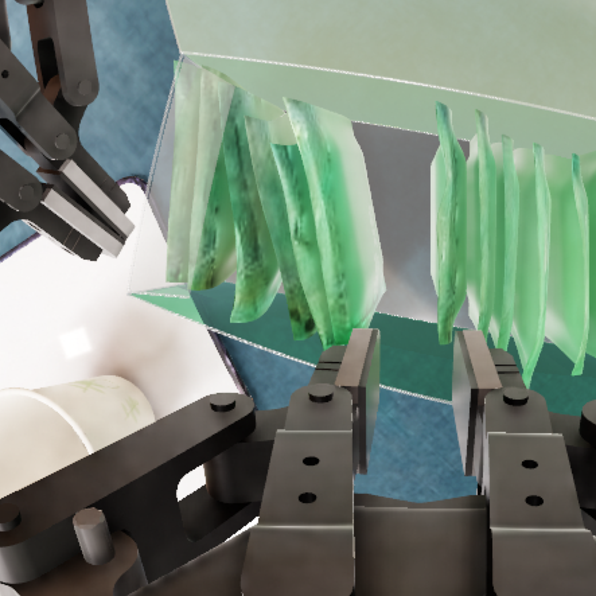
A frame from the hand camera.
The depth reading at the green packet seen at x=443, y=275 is 21 centimetres.
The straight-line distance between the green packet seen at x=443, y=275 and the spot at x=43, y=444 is 23 centimetres.
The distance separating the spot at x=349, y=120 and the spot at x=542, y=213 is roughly 12 centimetres.
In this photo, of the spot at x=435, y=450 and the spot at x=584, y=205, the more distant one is the spot at x=435, y=450.
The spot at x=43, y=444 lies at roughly 29 centimetres from the camera.
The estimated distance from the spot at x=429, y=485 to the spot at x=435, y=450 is 2 centimetres.
